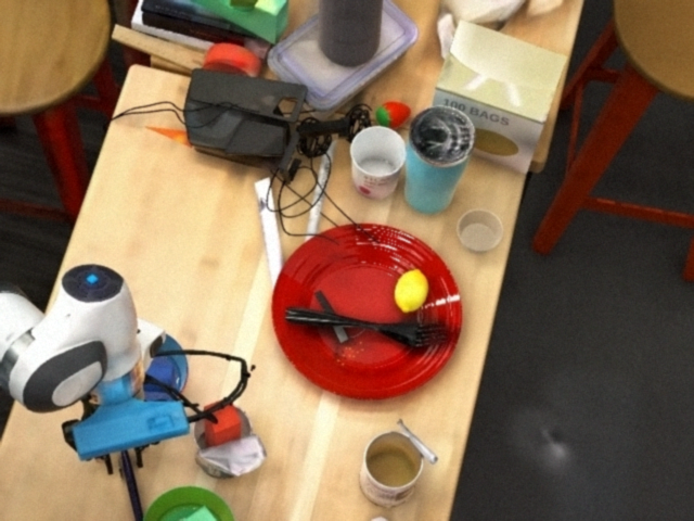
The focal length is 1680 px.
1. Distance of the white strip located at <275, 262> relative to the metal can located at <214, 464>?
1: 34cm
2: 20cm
1
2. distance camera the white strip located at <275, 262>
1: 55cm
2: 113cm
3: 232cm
3
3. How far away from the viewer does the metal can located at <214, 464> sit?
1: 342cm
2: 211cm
2
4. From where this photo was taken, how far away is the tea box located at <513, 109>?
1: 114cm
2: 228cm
2
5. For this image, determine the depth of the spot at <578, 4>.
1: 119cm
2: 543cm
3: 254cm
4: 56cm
3
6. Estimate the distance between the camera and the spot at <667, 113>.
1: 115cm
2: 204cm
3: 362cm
3
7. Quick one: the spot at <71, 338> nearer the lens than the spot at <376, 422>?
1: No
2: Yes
2
